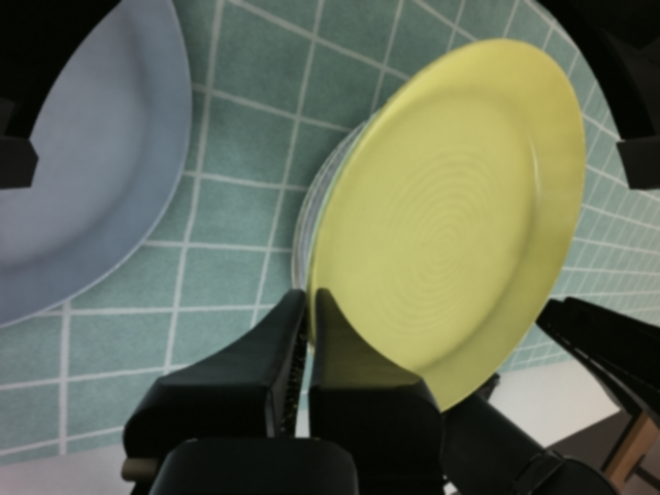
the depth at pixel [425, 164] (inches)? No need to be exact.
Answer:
Approx. 6 in
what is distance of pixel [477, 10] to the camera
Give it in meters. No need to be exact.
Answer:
Approx. 0.22 m
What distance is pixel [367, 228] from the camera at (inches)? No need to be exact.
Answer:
Approx. 6 in
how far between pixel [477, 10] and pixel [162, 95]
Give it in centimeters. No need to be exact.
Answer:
Approx. 20 cm
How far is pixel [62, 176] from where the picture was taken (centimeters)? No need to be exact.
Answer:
Approx. 14 cm
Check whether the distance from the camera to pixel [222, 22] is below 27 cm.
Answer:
Yes
